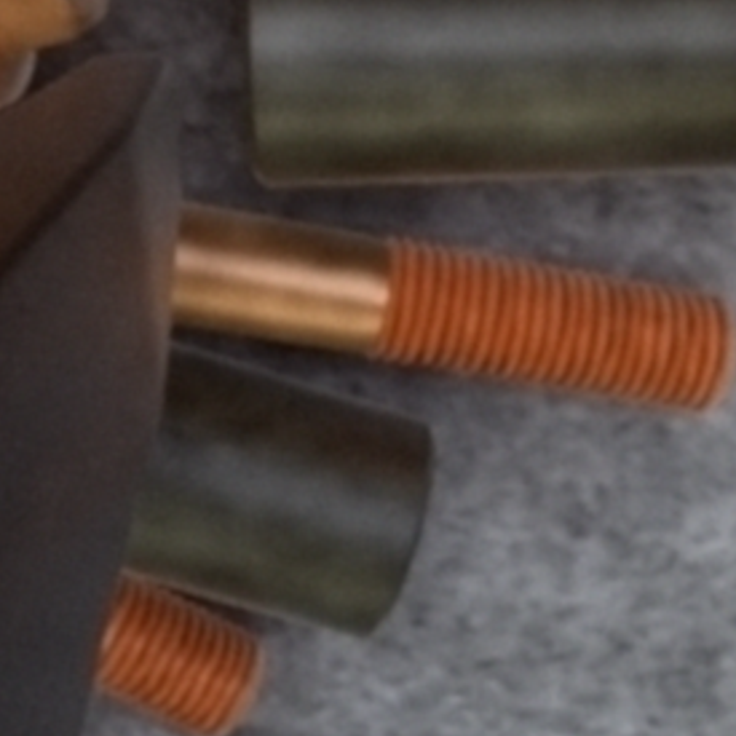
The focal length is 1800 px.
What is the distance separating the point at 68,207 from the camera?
8.3cm

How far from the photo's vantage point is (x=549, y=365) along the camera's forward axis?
13.6 centimetres

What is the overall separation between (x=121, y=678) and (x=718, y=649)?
5.2cm

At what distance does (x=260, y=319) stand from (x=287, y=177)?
1.3 centimetres

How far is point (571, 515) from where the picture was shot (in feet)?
0.507

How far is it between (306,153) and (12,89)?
0.021 m

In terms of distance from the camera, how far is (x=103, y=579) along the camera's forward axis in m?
0.094

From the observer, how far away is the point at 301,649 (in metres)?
0.161

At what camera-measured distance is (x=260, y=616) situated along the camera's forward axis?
15.9cm

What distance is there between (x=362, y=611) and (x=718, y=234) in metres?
0.041

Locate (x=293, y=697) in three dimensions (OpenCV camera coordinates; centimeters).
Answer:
(-0.7, 2.9, 16.3)

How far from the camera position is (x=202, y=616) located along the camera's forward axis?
6.06 inches

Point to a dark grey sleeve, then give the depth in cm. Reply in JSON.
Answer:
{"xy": [464, 20], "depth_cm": 11.7}

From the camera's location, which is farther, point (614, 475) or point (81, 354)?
point (614, 475)

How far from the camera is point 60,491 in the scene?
0.086 metres

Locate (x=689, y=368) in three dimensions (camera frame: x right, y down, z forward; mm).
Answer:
(24, 0, 137)
